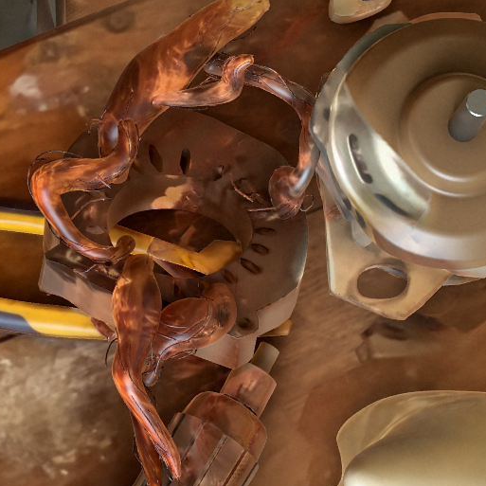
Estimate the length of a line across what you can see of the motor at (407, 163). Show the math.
Real span ≈ 13.6 cm
Edges: (407, 22), (407, 317)
Apparent span = 317 - 22 = 295 px
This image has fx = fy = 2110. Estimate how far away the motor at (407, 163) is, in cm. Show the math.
Depth = focal length · real span / apparent span = 2110 · 13.6 / 295 = 97.3 cm
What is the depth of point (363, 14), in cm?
102.2
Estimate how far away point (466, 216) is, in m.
0.92
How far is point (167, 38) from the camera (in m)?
0.94
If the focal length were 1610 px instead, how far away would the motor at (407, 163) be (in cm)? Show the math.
Depth = focal length · real span / apparent span = 1610 · 13.6 / 295 = 74.2 cm
